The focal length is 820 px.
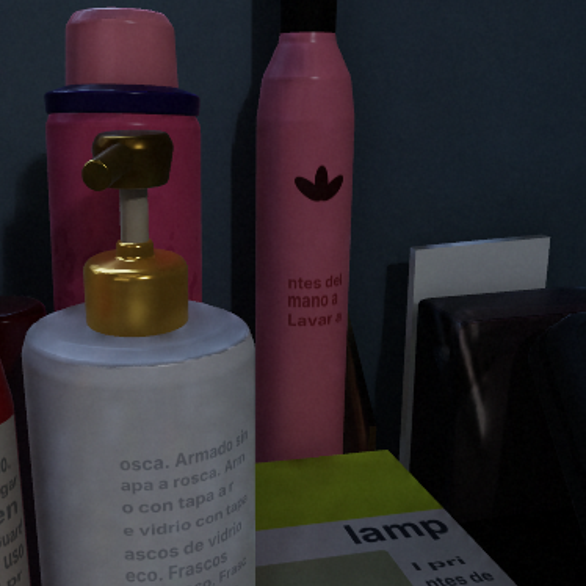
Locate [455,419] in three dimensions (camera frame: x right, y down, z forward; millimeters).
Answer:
(85, 67, 444)

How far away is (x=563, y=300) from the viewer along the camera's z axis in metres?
0.473

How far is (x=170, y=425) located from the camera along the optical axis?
0.801 ft

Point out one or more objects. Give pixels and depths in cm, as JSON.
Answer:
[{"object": "white card", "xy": [506, 273], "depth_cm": 49.1}, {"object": "tall pink bottle", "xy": [298, 317], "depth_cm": 42.9}]

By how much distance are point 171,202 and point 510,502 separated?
0.900ft

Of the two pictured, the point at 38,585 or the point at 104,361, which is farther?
the point at 38,585

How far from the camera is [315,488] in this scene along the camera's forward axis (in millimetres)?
401

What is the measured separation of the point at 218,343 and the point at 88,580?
0.088m

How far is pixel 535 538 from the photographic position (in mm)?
448

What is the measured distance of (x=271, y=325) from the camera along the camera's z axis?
435mm

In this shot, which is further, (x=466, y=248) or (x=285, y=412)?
(x=466, y=248)

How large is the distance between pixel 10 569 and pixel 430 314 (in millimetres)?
278

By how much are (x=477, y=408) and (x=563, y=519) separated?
85 mm

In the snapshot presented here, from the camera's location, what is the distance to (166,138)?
24.8cm

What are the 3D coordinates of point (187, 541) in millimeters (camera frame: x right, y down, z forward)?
(-33, 78, 257)

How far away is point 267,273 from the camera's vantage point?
431 millimetres

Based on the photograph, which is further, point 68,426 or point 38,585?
point 38,585

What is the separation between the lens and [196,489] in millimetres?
254
